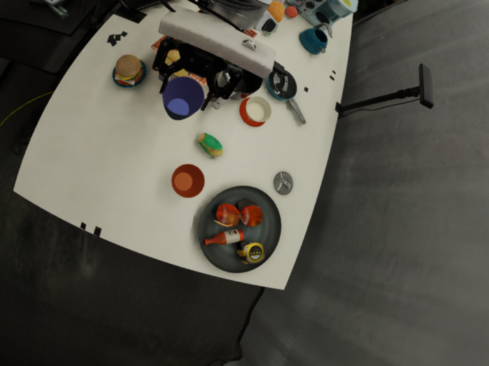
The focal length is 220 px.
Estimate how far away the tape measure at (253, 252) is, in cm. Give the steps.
Physical size ~ 8.2 cm
Opposite edges: (236, 252), (265, 252)
Size in the image = 265 - 236 = 29 px
Depth = focal length * physical size / size in the image = 220 * 8.2 / 29 = 62.2 cm
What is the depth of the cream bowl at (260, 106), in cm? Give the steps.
Physical size ~ 7.6 cm
Opposite edges: (245, 108), (271, 108)
Size in the image = 271 - 245 = 26 px
Depth = focal length * physical size / size in the image = 220 * 7.6 / 26 = 64.3 cm
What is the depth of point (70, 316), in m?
0.92
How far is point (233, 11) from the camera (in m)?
0.20
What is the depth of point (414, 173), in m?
0.77
